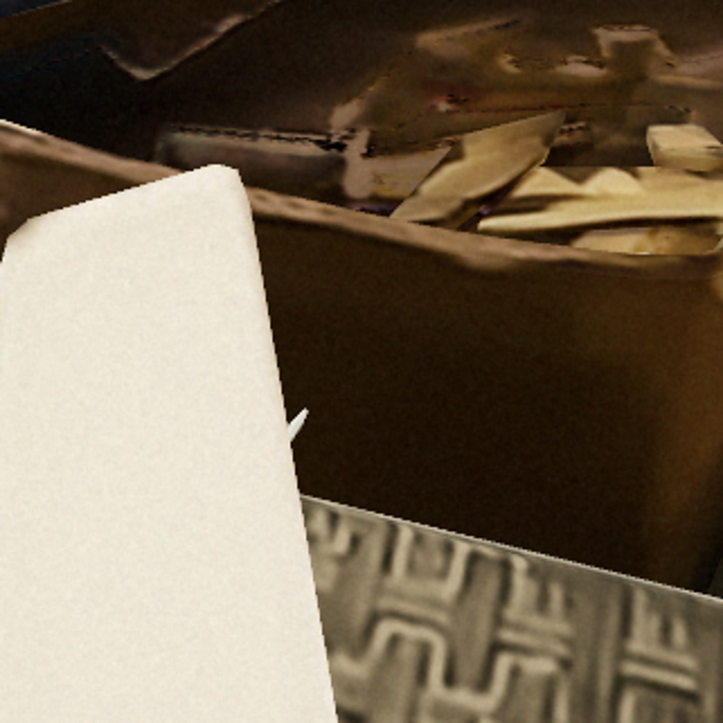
Operator: closer one? the spot at <39, 679> / the spot at <50, 325>
Robot: The spot at <39, 679>
Operator: For this image, determine the depth of the spot at <334, 16>. Give it in centimetres. A rough figure will do.
Robot: 50 centimetres
Operator: Estimate how far from the lens the spot at <561, 485> is. Give it in centimetres. A rough figure will do.
Robot: 34 centimetres
Operator: How much further from the lens than the spot at <525, 620> is the spot at <629, 176> (centimetres)? A rough figure will do.
Robot: 21 centimetres
Operator: From where this photo was taken, how far away is the spot at <413, 519> (centimetres)? A rough figure will do.
Robot: 35 centimetres
